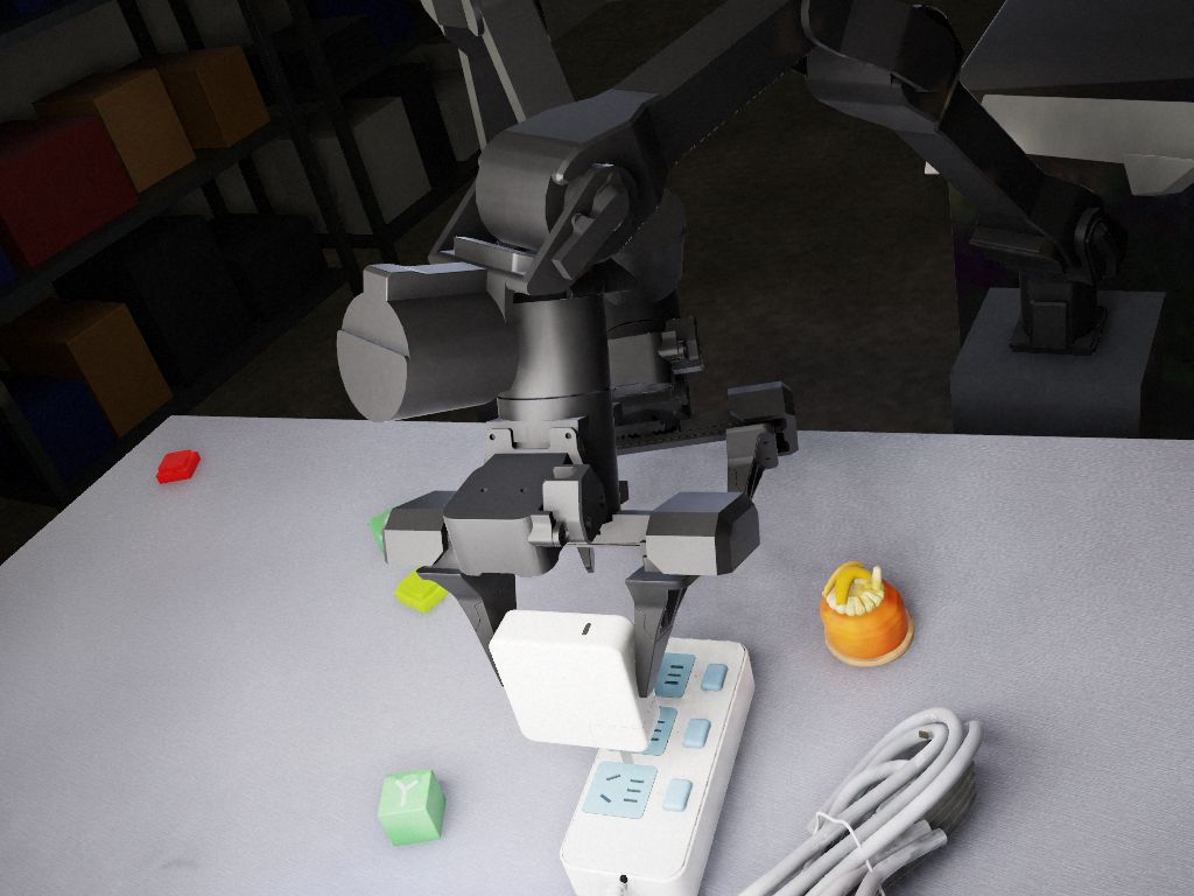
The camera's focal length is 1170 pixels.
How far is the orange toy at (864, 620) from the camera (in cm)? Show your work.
Actual size ≈ 6.4 cm
Endpoints: (837, 568), (886, 664)
Size in the image = √((886 - 837)² + (664 - 568)²) = 108 px
Depth = focal length · actual size / size in the image = 1170 · 6.4 / 108 = 69.3 cm
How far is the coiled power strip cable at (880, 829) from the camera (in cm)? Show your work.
Actual size ≈ 5.3 cm
Endpoints: (836, 788), (917, 864)
Size in the image = √((917 - 836)² + (864 - 788)²) = 111 px
Depth = focal length · actual size / size in the image = 1170 · 5.3 / 111 = 55.9 cm
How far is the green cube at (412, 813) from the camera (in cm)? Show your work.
Actual size ≈ 3.9 cm
Endpoints: (406, 772), (417, 842)
Size in the image = √((417 - 406)² + (842 - 772)²) = 71 px
Depth = focal length · actual size / size in the image = 1170 · 3.9 / 71 = 64.3 cm
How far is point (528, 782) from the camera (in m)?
0.69
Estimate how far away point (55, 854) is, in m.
0.74
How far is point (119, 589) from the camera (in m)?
0.96
